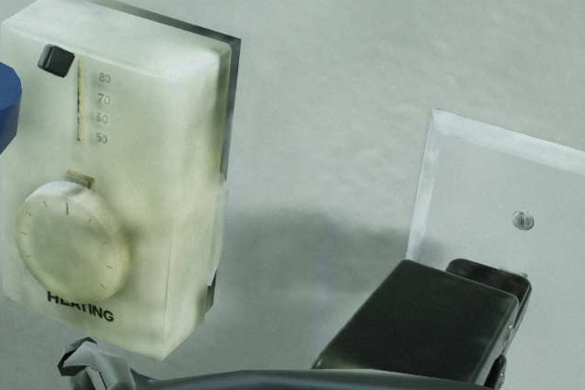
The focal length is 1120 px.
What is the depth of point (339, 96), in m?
0.37
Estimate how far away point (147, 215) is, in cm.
36.8
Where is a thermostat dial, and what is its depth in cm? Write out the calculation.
Position in the image: (77, 219)
Endpoints: (28, 197), (120, 289)
Size in the image = √((120 − 28)² + (289 − 197)²) = 130 px
True size ≈ 4.4 cm
Depth = focal length × true size / size in the image = 1120 × 4.4 / 130 = 37.9 cm
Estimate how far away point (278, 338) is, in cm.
42.0
